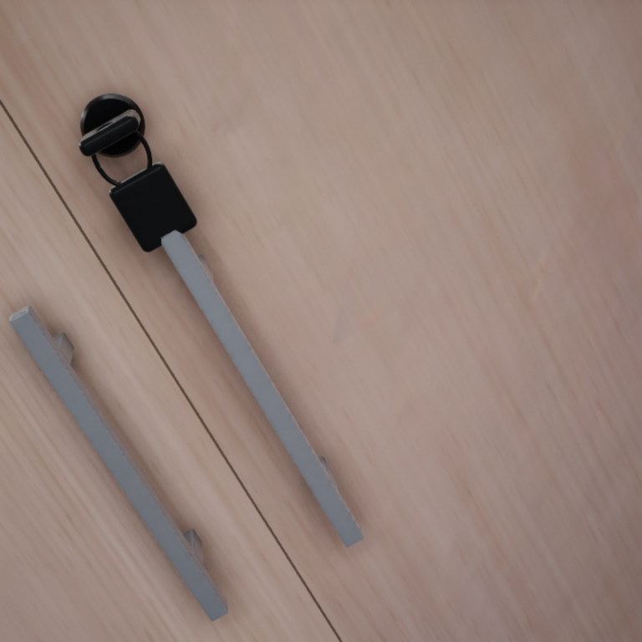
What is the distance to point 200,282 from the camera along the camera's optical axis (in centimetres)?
41.0

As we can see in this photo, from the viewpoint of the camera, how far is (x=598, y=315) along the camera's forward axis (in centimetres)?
46.2

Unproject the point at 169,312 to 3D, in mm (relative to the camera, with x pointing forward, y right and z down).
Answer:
(440, -58, -3)

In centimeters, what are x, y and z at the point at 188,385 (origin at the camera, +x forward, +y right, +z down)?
(44.9, -5.1, 2.5)

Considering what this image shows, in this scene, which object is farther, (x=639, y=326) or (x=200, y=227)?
(x=639, y=326)

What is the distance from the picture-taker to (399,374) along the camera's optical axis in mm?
459

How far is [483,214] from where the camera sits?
0.444 meters

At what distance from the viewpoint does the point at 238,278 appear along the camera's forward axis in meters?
0.440

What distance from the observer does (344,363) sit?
1.492ft

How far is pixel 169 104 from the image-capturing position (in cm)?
41.8

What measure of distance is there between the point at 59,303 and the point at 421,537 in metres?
0.176

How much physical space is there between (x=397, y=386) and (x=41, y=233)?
0.149 m

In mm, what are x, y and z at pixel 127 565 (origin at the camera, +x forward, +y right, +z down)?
(468, -78, 99)

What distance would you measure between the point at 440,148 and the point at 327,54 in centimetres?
5.5

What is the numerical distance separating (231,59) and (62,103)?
6.2 centimetres

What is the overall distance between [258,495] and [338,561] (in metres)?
0.045

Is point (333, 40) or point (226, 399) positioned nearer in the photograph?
point (333, 40)

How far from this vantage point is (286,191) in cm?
43.2

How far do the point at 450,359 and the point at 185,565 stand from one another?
130mm

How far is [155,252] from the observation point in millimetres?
433

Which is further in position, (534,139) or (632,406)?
(632,406)
